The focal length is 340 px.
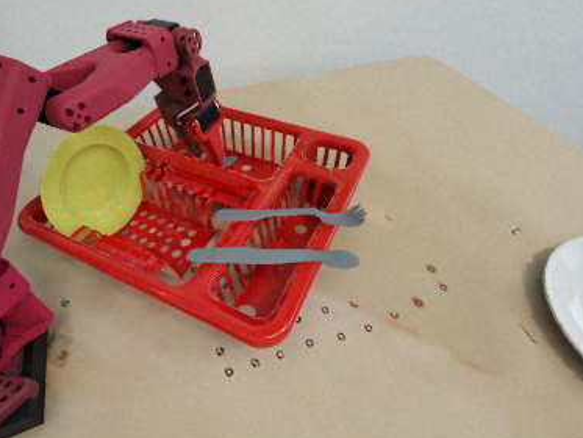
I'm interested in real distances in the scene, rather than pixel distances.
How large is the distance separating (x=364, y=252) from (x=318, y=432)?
183 millimetres

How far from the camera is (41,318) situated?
0.264 meters

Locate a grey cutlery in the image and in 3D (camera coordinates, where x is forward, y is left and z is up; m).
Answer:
(222,215), at (0.321, 0.068, 0.005)

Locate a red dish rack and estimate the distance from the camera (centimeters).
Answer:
(280, 312), 26.2 centimeters

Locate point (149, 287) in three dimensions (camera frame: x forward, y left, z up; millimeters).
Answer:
(273, 119, -56)

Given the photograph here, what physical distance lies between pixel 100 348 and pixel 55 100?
0.218 m

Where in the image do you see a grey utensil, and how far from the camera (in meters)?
(222,255), 0.290 meters

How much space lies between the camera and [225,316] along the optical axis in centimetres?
25.8

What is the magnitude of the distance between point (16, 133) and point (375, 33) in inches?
29.54

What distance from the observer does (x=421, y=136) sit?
53.4 cm

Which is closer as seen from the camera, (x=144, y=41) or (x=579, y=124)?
(x=144, y=41)

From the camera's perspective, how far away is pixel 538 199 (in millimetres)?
448

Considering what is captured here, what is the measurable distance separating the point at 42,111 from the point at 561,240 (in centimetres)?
52.0

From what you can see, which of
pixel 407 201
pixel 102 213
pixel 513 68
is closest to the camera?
pixel 102 213

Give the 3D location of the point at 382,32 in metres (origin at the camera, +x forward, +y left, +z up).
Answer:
(0.750, -0.199, 0.420)

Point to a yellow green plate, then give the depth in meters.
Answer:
(74,197), 0.339 meters

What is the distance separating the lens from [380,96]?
61.7 cm

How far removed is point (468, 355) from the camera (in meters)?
0.314

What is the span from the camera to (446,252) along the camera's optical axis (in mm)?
388

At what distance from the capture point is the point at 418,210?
1.410ft

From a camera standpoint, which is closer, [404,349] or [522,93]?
[404,349]
